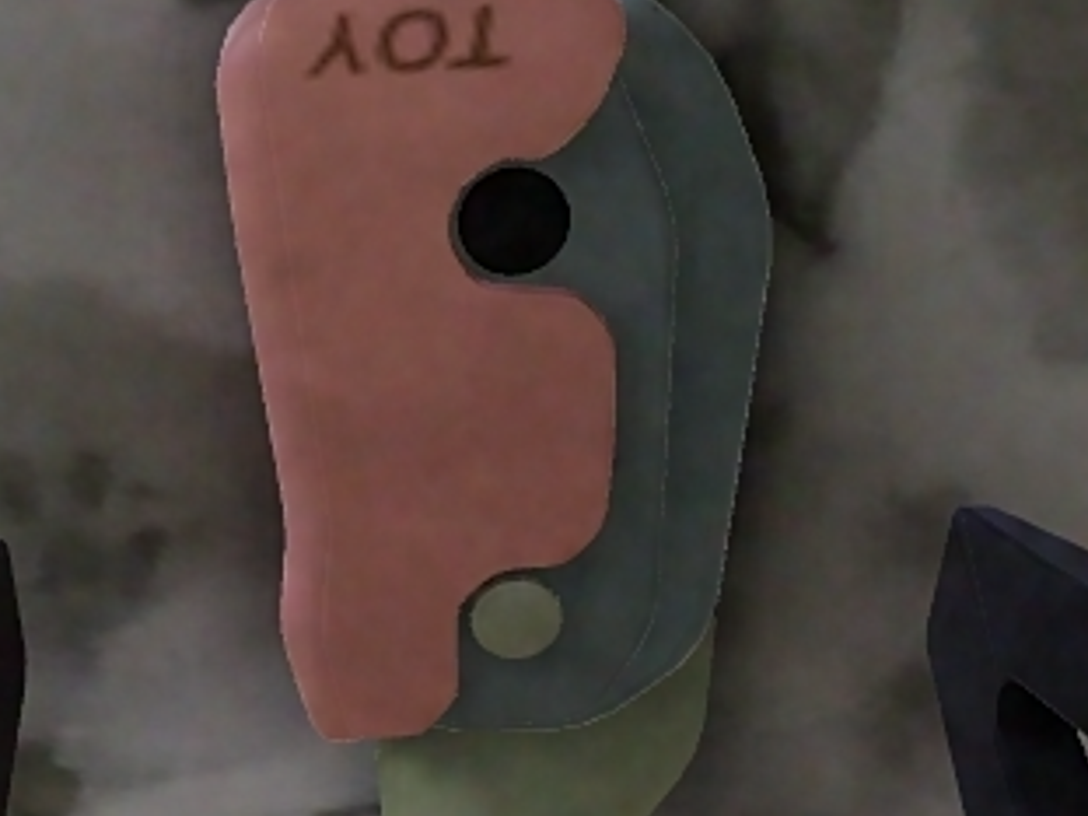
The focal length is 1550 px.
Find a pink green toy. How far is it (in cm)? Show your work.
Pixel: (481, 330)
Edge pixels: (277, 473), (748, 415)
Size in pixels = √((748 − 277)² + (473 − 415)²) = 475 px
True size ≈ 4.4 cm
Distance from the camera = focal length × true size / size in pixels = 1550 × 4.4 / 475 = 14.4 cm
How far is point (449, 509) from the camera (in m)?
0.140
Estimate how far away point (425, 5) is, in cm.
12.2
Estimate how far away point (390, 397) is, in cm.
13.6
